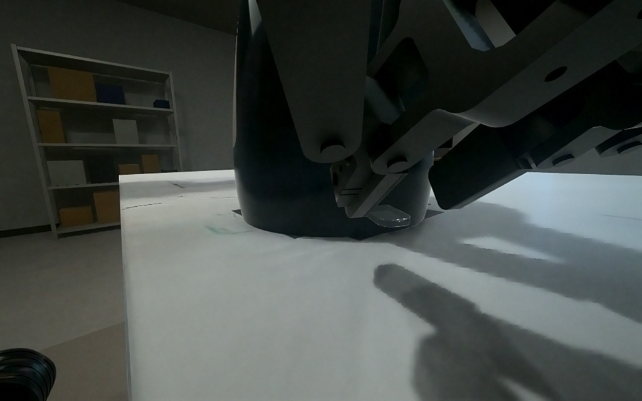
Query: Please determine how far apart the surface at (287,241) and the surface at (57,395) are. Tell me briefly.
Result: Best guess: 51.8 inches.
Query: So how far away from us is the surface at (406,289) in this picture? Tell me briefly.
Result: Around 3.5 inches.
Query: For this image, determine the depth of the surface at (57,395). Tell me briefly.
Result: Around 33.7 inches.
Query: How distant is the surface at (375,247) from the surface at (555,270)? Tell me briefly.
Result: Roughly 2.9 inches in a straight line.
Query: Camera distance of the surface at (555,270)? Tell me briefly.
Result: Close to 4.0 inches.
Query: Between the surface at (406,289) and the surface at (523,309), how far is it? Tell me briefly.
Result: Somewhere around 1.4 inches.
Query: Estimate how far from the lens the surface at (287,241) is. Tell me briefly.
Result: Approximately 5.6 inches.
